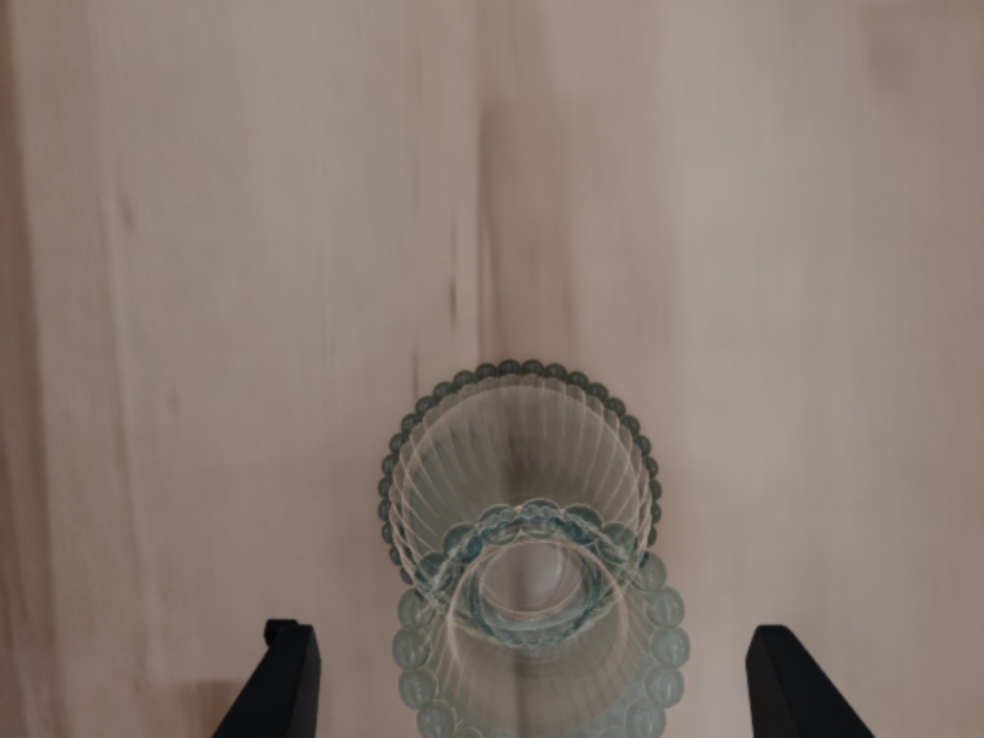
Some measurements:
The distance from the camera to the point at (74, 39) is 190 mm.
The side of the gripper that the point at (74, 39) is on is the left.
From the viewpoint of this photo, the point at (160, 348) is 195 mm away.
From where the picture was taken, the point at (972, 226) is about 192 mm away.
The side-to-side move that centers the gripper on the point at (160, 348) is 87 mm to the left.
